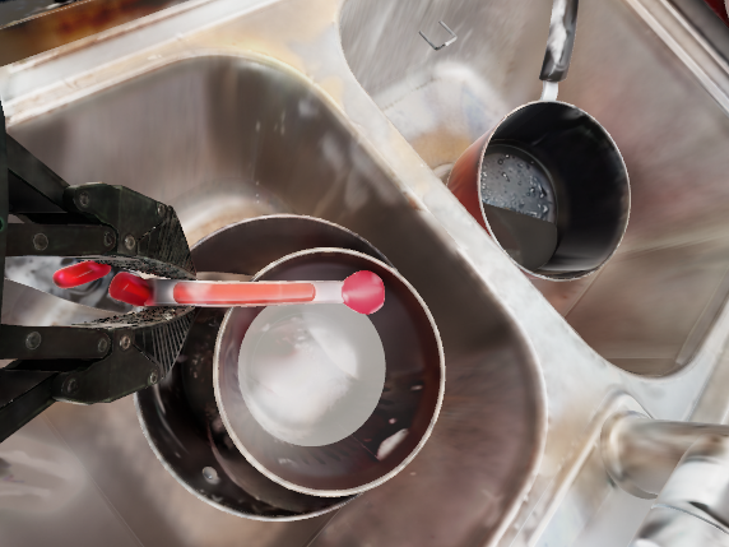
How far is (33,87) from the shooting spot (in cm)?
16.9

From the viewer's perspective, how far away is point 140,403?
0.189m

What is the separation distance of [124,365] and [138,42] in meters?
0.190

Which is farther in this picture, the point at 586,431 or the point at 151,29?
the point at 586,431

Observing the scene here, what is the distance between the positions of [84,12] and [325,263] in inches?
7.45

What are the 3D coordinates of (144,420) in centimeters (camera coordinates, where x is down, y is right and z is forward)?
(8.2, -12.5, 18.7)

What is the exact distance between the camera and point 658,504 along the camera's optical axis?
0.180 meters

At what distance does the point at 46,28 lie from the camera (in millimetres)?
162

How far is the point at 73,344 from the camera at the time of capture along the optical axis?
9.4 cm

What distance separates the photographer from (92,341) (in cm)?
10.2

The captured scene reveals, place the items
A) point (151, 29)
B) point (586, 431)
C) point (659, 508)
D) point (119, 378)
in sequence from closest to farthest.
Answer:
point (119, 378) < point (659, 508) < point (151, 29) < point (586, 431)

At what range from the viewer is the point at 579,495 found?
218 millimetres

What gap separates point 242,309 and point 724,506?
0.241 meters

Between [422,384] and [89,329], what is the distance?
199mm

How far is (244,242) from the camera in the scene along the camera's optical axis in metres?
0.263

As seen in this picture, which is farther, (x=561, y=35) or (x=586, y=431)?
(x=561, y=35)

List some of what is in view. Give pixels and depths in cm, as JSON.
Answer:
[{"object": "chrome tap", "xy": [719, 488], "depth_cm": 17.0}, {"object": "red saucepan", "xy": [575, 219], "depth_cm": 48.9}]

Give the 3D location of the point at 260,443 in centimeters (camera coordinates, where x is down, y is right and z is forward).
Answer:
(10.4, -6.6, 21.3)
